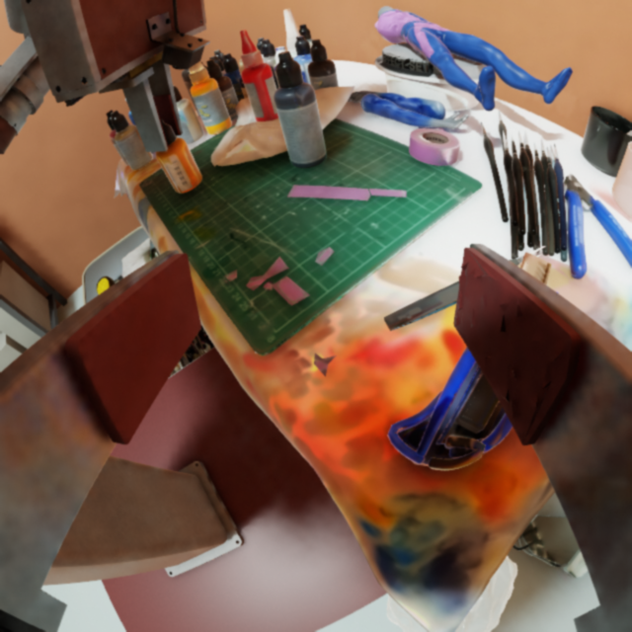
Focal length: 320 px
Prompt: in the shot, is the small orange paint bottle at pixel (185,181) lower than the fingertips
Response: No

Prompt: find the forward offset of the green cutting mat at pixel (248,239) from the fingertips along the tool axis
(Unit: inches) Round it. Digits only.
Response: 6

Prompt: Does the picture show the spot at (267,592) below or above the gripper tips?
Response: Below

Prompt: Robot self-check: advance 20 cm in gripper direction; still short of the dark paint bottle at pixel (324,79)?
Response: Yes

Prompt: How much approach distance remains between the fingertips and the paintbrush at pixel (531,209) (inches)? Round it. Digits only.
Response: 5

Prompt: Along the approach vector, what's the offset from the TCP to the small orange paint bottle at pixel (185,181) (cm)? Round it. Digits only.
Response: 22

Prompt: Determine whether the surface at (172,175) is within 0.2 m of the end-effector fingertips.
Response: No

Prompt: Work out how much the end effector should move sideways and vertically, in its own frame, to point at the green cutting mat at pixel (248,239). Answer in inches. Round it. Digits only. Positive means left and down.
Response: (2, 1)

